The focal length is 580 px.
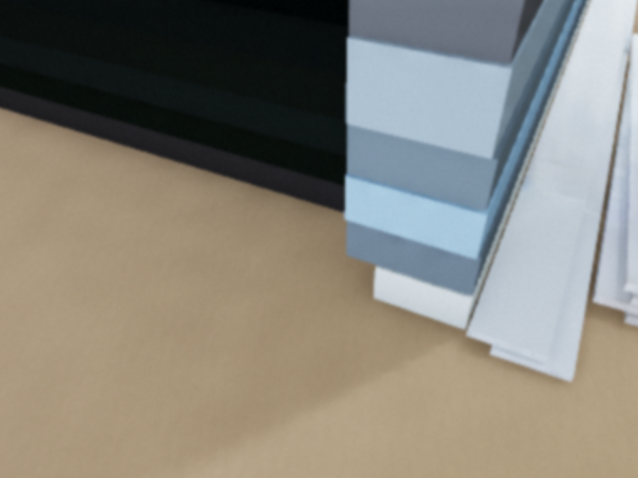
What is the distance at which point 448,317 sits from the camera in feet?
0.86

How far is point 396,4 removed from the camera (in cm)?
18.0

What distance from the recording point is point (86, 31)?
31.3cm

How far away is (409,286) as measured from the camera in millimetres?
261

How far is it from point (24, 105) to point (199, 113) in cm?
15.8

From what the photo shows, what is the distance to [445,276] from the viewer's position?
0.25m

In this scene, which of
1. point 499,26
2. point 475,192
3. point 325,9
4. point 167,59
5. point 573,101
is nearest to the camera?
point 499,26

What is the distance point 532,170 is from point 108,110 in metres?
0.26

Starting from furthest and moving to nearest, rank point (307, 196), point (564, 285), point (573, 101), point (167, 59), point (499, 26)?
1. point (573, 101)
2. point (307, 196)
3. point (167, 59)
4. point (564, 285)
5. point (499, 26)

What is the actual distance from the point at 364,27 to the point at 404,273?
11.1 cm

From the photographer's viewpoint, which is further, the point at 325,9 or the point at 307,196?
the point at 307,196

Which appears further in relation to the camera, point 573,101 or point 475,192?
point 573,101

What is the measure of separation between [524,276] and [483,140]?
10.2 cm

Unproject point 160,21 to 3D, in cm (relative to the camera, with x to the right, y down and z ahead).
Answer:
(-7.8, -10.7, 28.3)

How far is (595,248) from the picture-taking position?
0.29 meters

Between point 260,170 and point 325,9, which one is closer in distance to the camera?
point 325,9

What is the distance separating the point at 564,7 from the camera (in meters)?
0.29

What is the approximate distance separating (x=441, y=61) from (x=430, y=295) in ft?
0.36

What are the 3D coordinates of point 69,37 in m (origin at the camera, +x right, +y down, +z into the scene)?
(-0.139, -0.113, 0.322)

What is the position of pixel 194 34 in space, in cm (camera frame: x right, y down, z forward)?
(-6.0, -9.9, 27.9)

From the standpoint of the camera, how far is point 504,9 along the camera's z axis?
0.17m

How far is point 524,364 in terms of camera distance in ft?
0.81

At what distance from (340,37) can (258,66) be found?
0.161 feet
